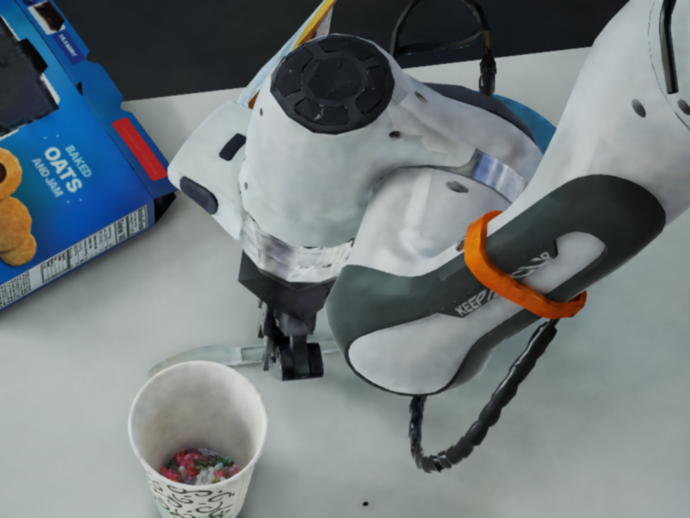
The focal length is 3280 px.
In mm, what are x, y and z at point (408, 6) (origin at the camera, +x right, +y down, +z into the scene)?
(41, -163, 2124)

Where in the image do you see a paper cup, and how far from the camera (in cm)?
[173,420], 213.9 cm

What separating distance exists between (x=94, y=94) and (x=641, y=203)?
610mm

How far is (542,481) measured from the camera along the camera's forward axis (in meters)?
2.184

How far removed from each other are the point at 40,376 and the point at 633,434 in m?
0.401

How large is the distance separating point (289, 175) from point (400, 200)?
67 mm

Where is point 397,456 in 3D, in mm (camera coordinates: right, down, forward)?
(35, 132, 2189)

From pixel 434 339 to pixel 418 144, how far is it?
0.387ft

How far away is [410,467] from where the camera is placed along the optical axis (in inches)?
86.05

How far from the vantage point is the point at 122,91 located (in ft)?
8.524

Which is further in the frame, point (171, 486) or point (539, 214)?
point (171, 486)

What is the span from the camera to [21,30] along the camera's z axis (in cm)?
227.7

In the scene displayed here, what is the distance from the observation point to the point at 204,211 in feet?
7.435

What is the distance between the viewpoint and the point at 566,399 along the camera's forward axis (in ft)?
7.254

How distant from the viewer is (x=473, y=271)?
1813 millimetres

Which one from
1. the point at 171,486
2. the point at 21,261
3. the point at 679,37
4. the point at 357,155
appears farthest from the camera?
the point at 21,261

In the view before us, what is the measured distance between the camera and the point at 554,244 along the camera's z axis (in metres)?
1.782
